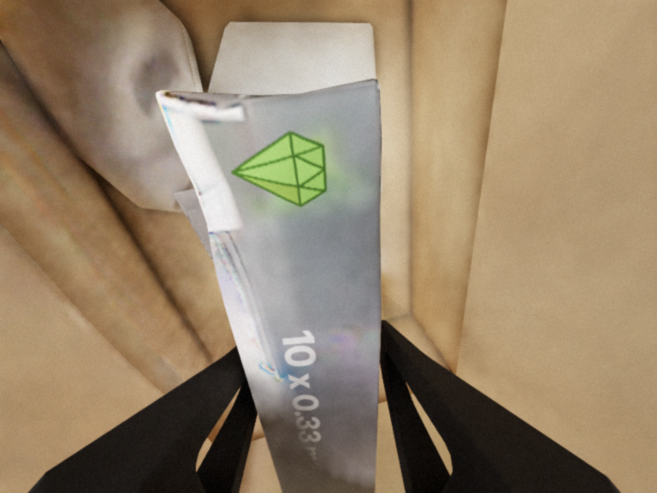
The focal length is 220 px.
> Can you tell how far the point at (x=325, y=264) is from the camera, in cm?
Approximately 5.4 centimetres.
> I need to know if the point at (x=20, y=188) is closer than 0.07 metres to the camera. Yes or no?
No.
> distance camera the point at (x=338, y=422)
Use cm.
Approximately 8.3 centimetres.
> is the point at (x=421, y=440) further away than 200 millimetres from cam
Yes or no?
No.
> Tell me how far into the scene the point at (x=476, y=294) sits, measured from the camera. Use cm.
Approximately 15.1 centimetres.
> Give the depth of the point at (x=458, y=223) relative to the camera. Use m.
Approximately 0.169 metres.
